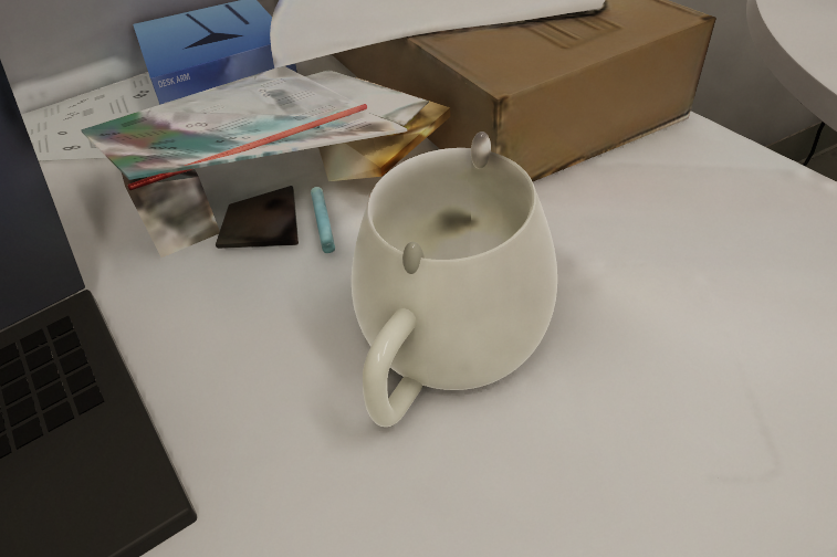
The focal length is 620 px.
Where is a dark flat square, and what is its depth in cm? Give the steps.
Location: (265, 217)
Endpoints: (223, 219), (296, 215)
Span in the image = √((296 − 223)² + (219 − 215)²) = 73 px
Real span ≈ 6.1 cm
Distance = focal length × real span ÷ span in the image = 620 × 6.1 ÷ 73 = 51.8 cm
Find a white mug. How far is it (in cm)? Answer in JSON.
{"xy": [470, 242], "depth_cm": 40.8}
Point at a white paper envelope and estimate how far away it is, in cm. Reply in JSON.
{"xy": [334, 6], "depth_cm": 54.6}
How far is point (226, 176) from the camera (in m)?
0.55
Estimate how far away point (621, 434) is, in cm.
32.0
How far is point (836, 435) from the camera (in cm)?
30.2
